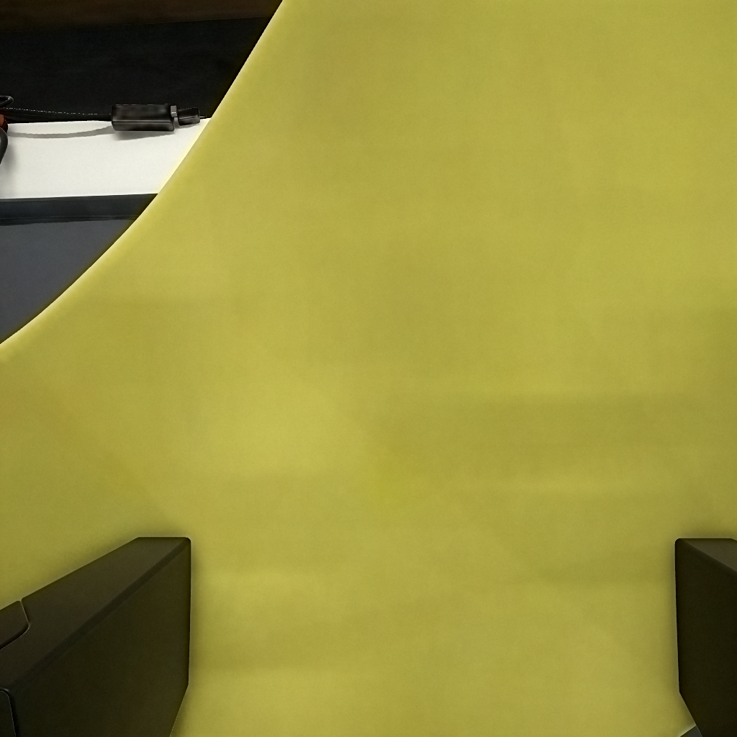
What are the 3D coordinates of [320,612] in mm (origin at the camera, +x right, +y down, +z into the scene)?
(-6, 33, 93)

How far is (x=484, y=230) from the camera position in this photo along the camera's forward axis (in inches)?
3.63

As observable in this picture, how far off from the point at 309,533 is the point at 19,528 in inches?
1.54

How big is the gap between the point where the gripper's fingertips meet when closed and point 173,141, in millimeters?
707

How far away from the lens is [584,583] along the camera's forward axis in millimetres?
93

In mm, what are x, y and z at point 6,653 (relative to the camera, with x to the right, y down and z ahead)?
(-32, 25, 62)

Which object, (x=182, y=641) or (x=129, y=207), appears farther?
(x=129, y=207)

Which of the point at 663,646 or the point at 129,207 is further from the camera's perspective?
the point at 129,207

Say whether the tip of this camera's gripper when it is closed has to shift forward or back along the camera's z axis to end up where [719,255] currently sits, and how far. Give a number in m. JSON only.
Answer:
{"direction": "back", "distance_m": 0.017}

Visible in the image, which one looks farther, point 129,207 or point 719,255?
point 129,207

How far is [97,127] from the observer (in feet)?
2.44

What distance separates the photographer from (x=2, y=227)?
66.4 cm

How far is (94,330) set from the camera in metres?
0.09

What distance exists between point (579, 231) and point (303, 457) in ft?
0.15

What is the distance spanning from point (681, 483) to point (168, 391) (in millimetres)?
69

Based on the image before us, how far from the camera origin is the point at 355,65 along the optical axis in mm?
92

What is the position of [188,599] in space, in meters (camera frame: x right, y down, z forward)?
(-0.024, 0.031, 0.093)

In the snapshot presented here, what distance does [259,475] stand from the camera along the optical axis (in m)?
0.09

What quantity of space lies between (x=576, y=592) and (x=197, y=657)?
0.05 meters

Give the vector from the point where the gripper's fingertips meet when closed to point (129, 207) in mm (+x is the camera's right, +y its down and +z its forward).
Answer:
(-234, -180, 555)

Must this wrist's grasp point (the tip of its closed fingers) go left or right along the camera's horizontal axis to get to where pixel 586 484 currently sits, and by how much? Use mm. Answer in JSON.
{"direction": "right", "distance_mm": 21}

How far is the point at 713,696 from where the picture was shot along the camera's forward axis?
85 millimetres

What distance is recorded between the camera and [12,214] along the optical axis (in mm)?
665

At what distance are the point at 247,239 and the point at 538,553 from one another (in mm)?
57
